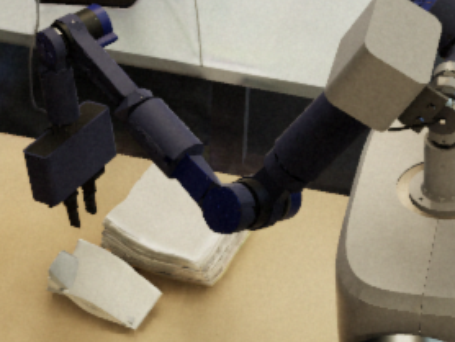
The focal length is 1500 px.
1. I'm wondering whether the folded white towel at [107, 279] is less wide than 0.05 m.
No
